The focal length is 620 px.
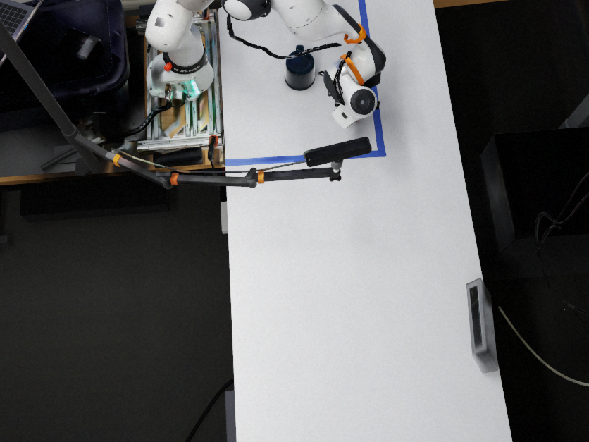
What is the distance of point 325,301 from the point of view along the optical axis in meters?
1.842

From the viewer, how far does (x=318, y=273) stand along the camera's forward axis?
1870mm

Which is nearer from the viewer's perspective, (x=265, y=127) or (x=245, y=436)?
(x=245, y=436)

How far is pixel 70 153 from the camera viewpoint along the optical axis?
198.7 centimetres

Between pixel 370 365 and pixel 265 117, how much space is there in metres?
0.865

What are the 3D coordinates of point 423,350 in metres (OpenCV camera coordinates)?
(0.371, 0.374, 1.793)

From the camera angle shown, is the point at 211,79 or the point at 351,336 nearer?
the point at 351,336

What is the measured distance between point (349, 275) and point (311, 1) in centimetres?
79.6

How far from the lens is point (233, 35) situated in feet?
5.284

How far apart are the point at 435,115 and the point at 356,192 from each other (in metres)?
0.383

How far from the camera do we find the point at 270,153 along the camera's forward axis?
6.586 feet

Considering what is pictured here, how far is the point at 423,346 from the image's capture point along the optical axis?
179.7cm

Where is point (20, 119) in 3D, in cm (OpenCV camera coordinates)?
(-87.8, -32.6, 196.2)

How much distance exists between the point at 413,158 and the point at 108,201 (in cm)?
125.1

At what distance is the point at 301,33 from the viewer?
5.104 ft

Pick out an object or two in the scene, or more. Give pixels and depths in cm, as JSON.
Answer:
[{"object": "dark mug", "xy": [300, 65], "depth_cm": 201.5}]

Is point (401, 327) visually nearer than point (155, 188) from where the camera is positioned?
Yes

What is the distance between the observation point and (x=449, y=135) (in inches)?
79.82
